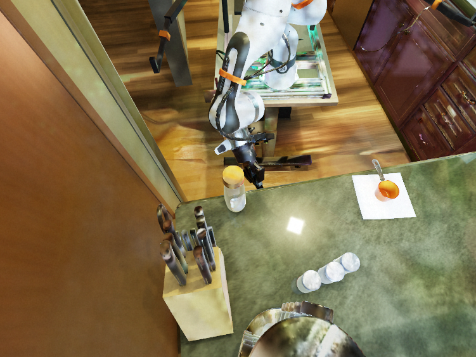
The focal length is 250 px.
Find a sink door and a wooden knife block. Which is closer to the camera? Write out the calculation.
Sink door: at (398, 89), depth ≈ 183.9 cm
Wooden knife block: at (186, 272), depth ≈ 46.7 cm
Compare the depths: 46.7 < 183.9
Closer: wooden knife block
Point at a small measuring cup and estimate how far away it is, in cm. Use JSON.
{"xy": [390, 188], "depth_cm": 75.9}
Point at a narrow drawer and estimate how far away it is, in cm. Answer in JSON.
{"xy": [457, 91], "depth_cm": 143.4}
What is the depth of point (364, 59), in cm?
220.8
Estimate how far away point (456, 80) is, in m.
1.436
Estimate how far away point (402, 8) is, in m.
1.692
